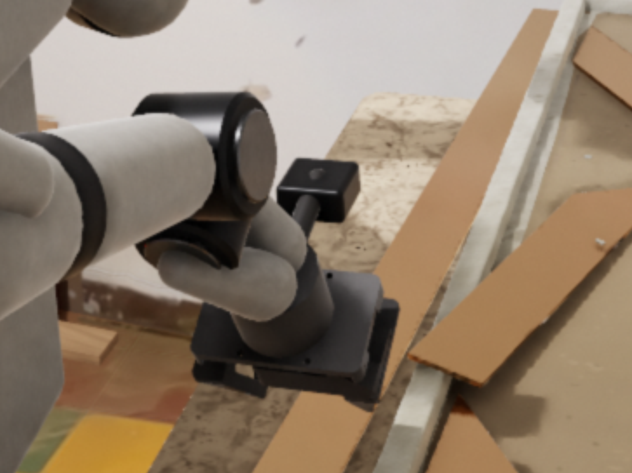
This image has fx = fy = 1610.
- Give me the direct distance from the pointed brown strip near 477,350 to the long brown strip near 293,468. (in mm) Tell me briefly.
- Approximately 155 millimeters.
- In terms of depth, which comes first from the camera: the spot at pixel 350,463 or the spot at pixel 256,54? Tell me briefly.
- The spot at pixel 350,463 is closer to the camera.
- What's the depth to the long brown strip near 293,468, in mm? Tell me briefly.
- Roughly 1135 millimeters from the viewpoint.
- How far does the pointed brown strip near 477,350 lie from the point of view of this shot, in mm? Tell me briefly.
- It's about 1111 millimeters away.
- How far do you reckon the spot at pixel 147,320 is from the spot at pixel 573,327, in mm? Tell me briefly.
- About 1869 millimeters.
